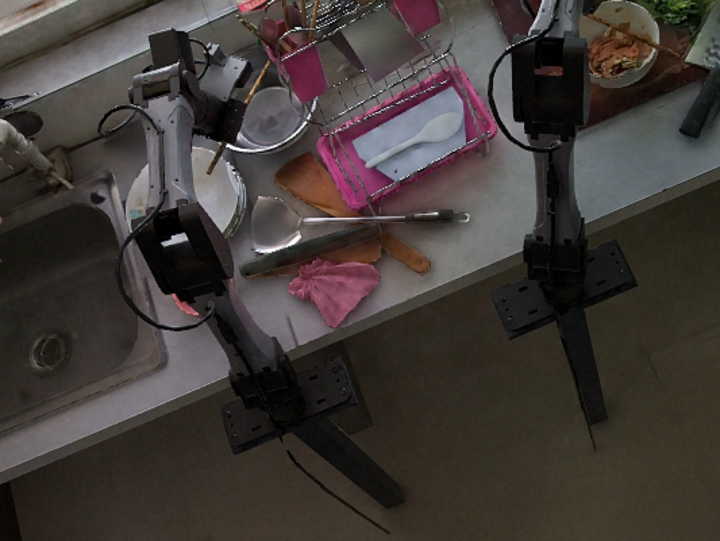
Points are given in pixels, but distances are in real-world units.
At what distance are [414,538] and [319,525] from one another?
0.210 meters

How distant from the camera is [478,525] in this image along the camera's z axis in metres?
2.476

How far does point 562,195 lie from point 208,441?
1340 millimetres

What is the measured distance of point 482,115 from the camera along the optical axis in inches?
75.52

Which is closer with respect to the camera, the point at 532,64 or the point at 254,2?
the point at 532,64

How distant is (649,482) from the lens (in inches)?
95.42

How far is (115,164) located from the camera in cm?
210.2

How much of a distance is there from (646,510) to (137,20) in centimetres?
137.5

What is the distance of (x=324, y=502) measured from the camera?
257.5 centimetres

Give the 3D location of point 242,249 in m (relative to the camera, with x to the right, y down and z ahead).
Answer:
(-0.195, -0.035, 1.977)

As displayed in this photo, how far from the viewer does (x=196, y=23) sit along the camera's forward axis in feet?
6.472

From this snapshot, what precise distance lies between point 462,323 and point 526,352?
0.157 meters

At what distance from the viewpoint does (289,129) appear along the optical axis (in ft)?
6.682

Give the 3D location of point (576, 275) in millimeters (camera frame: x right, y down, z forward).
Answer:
(314, 7, 1724)

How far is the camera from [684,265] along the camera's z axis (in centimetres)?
257.0

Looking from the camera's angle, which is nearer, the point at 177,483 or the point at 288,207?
the point at 288,207
